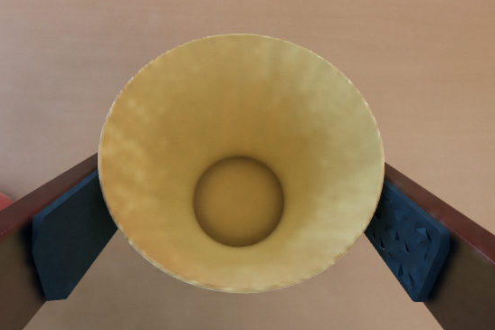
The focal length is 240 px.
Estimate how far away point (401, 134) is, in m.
0.209
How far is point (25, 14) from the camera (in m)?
0.264
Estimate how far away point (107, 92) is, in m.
0.220
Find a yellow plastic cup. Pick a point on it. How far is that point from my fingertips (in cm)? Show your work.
Where the fingertips would meet: pixel (241, 161), depth ~ 9.6 cm
Yellow plastic cup: pixel (221, 137), depth ~ 12.9 cm
Ahead = object depth - fingertip depth = 12.9 - 9.6 = 3.3 cm
Right of the fingertips ~ -1.1 cm
Down from the fingertips ~ -1.0 cm
Total distance = sqrt(ahead**2 + right**2 + down**2) = sqrt(3.3**2 + (-1.1)**2 + (-1.0)**2) = 3.6 cm
